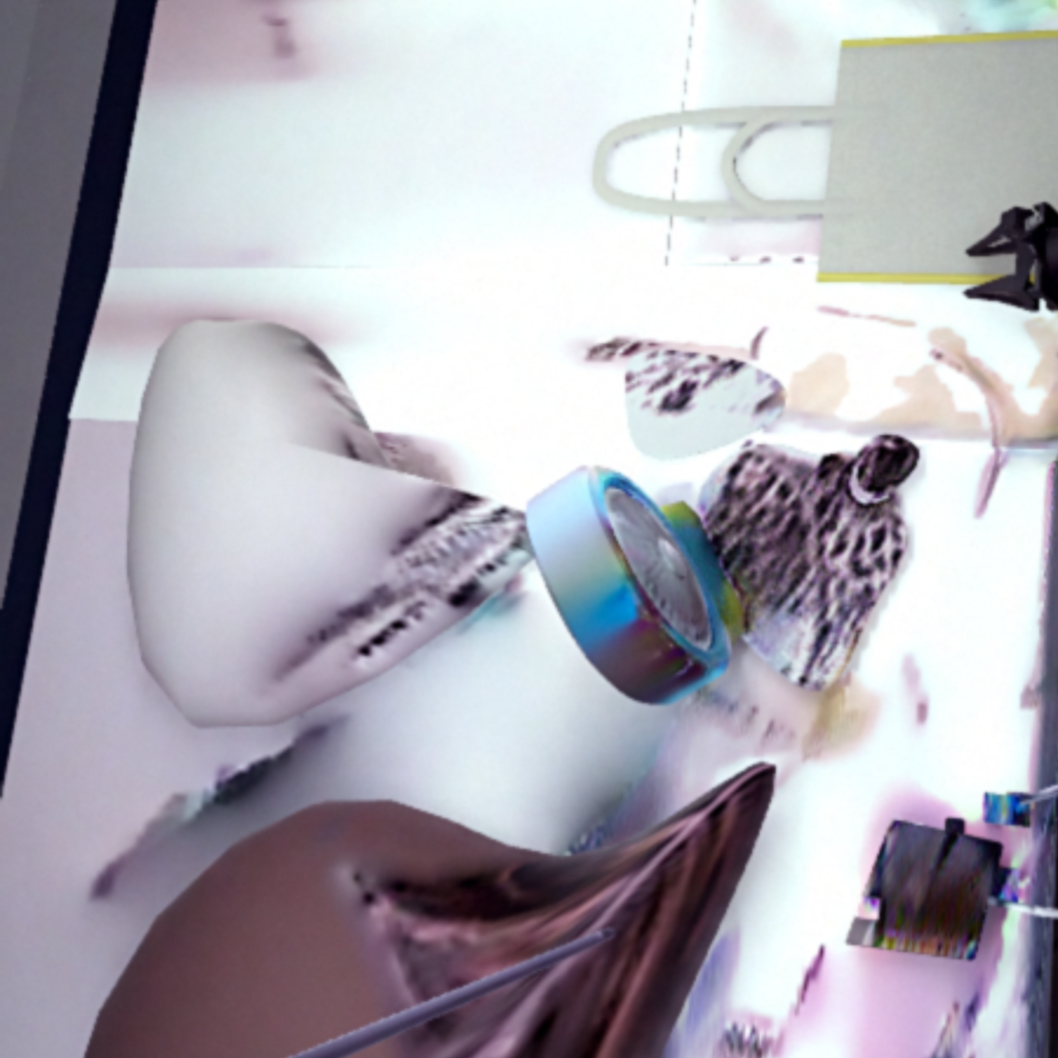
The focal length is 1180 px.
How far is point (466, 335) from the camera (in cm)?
152.3
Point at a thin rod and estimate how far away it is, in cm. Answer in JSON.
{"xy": [414, 1016], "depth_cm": 67.0}
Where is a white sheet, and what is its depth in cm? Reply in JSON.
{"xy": [433, 142], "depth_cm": 159.8}
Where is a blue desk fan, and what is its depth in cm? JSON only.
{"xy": [671, 638], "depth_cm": 114.4}
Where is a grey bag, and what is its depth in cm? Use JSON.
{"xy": [962, 118], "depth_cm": 139.0}
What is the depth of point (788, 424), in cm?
138.2
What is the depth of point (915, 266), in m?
1.376
